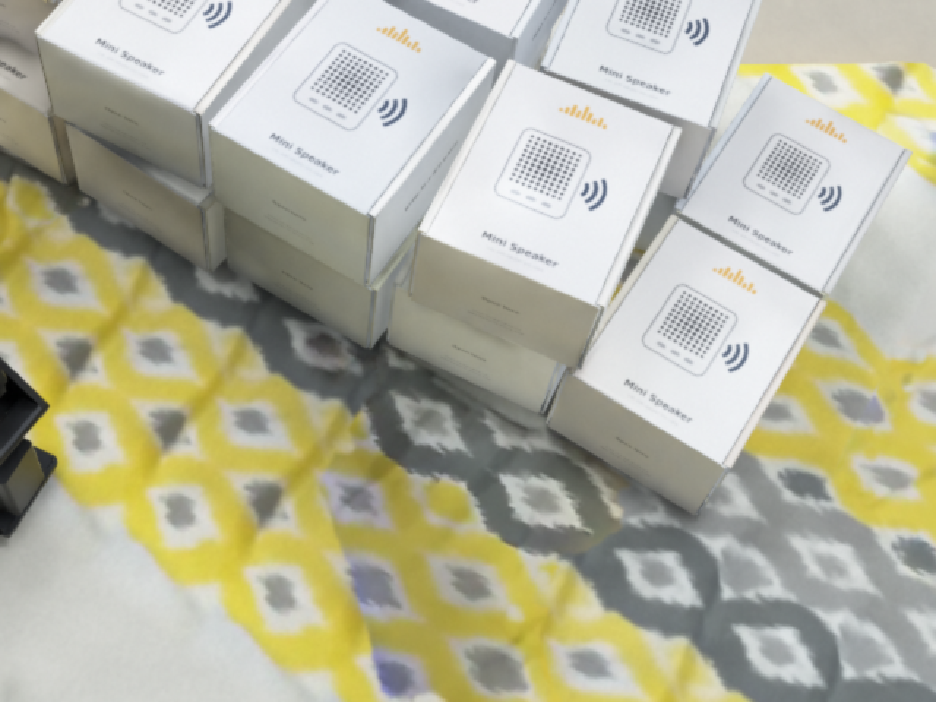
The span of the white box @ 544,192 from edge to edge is 13.1 centimeters.
